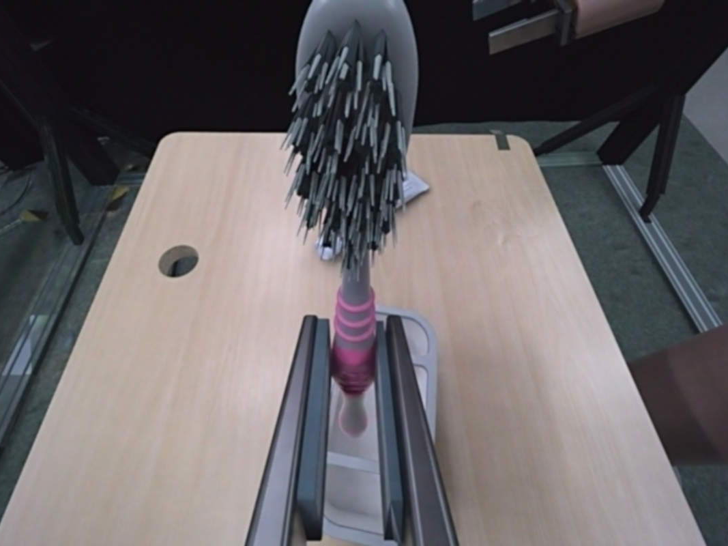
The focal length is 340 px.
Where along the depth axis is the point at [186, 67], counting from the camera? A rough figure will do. 128 cm
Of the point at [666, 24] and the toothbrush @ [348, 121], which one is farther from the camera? the point at [666, 24]
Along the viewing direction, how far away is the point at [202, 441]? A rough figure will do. 31 cm
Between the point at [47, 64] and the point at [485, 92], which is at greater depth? the point at [485, 92]
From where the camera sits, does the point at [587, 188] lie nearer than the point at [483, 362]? no
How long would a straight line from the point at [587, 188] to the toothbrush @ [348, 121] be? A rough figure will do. 164 cm
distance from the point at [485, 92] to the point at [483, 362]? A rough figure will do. 145 cm
